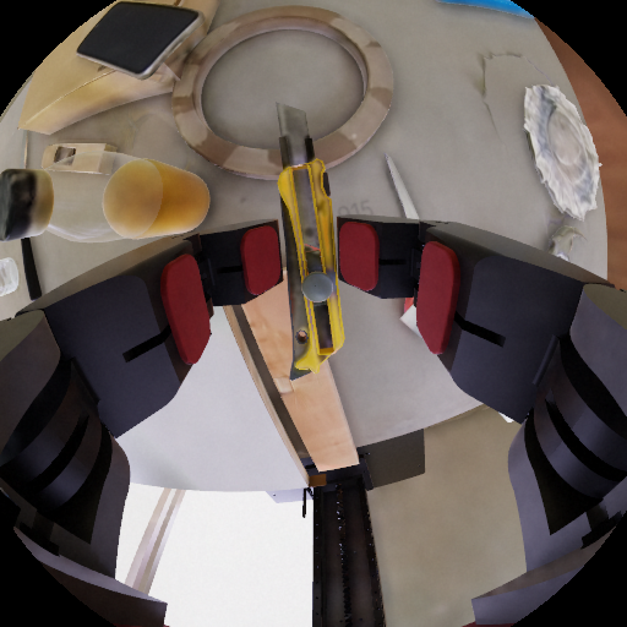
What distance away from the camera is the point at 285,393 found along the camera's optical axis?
26.6 cm

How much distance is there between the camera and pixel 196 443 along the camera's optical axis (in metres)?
0.294

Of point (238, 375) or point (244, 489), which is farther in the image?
point (244, 489)

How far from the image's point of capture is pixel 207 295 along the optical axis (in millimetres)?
121

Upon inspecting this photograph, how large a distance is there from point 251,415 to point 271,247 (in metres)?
0.211

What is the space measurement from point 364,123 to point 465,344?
0.670 ft

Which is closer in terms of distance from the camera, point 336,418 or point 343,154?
point 343,154

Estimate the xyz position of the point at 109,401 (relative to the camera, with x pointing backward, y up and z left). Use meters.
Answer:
(-0.049, -0.023, 0.054)

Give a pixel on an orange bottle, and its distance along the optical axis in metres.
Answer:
[118,185], 0.092 metres

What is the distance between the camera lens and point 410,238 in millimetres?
110

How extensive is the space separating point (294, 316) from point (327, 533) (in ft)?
2.027

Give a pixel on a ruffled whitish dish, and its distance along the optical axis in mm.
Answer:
(565, 173), 179 mm

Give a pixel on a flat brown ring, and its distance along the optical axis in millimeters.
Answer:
(216, 41), 134 millimeters

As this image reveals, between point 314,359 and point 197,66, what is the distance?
11.68 inches

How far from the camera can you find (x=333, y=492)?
0.582 meters

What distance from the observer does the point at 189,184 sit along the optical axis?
0.166m

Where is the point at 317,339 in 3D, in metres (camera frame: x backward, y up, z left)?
(-0.178, -0.018, -0.003)

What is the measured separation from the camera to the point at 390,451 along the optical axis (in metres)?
0.607

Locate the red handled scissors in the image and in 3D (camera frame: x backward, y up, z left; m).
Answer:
(396,175), at (-0.201, 0.125, -0.075)

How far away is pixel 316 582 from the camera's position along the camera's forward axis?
1.055 feet

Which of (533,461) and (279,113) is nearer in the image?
(533,461)
